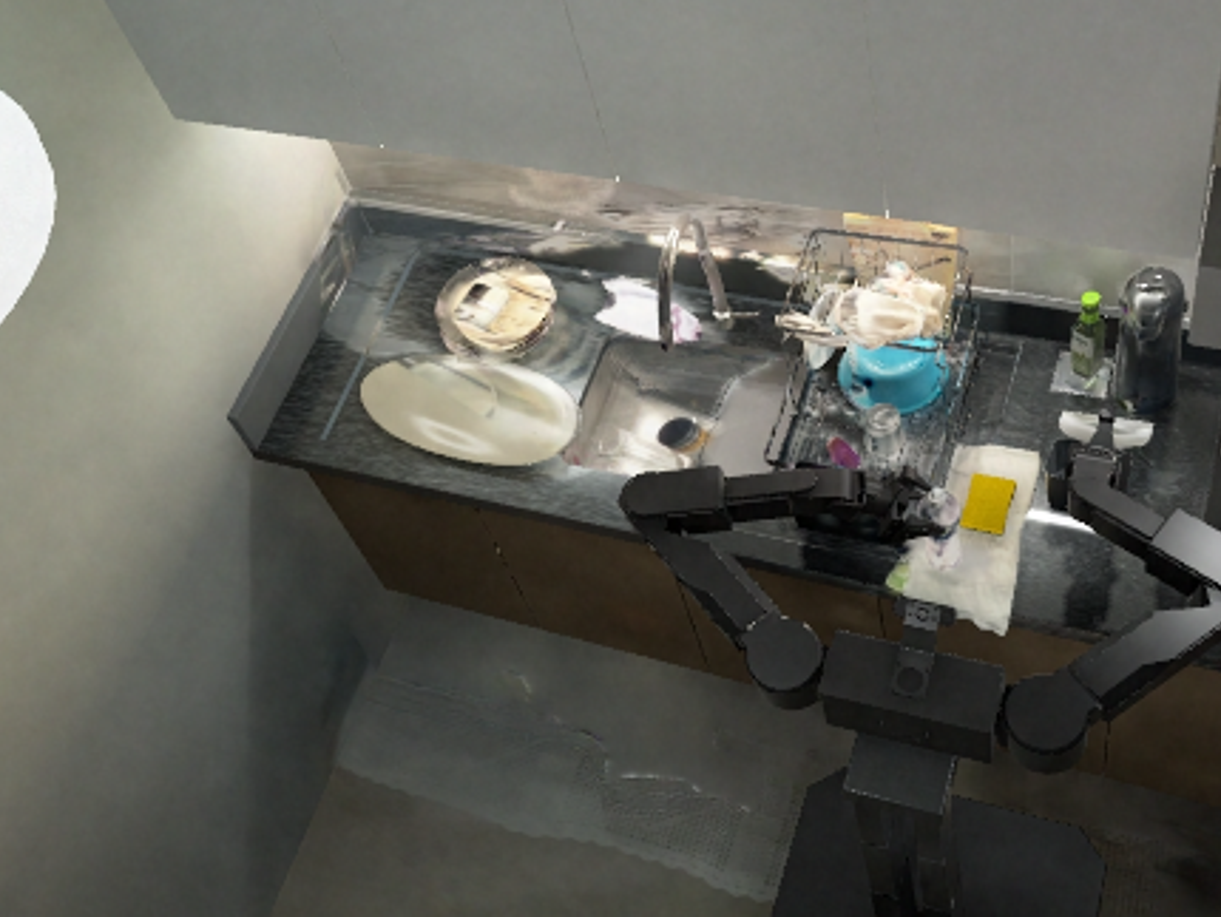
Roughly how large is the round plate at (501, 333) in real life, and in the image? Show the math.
Real span: about 24.9 cm
Opposite edges: (437, 302), (550, 302)
Apparent span = 550 - 437 = 113 px
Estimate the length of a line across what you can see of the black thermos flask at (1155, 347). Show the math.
Real span: about 10.4 cm
Opposite edges: (1118, 342), (1180, 351)
Apparent span = sqrt((1180 - 1118)^2 + (351 - 342)^2) = 63 px
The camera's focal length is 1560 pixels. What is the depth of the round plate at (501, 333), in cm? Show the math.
Depth = focal length * real span / apparent span = 1560 * 24.9 / 113 = 343.8 cm
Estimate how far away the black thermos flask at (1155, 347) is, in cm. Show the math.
Depth = focal length * real span / apparent span = 1560 * 10.4 / 63 = 257.5 cm
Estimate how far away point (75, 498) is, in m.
2.77
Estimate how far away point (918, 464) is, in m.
2.88
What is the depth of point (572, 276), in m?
3.36
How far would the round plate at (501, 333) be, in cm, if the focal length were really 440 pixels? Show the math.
Depth = focal length * real span / apparent span = 440 * 24.9 / 113 = 97.0 cm
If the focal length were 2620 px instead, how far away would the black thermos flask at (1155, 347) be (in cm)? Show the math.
Depth = focal length * real span / apparent span = 2620 * 10.4 / 63 = 432.5 cm
